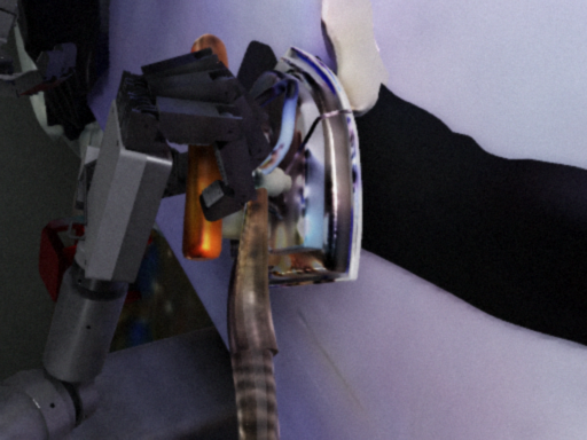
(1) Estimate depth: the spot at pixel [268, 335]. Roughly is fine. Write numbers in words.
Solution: Thirty-seven centimetres.
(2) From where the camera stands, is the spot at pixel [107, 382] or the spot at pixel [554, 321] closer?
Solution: The spot at pixel [554, 321].
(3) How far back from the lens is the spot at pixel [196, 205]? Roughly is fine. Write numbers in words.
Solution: Forty-one centimetres.
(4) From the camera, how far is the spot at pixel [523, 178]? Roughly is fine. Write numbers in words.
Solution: Thirty-six centimetres.
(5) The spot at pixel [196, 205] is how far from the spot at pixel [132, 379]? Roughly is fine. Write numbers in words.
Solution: Thirty-five centimetres.
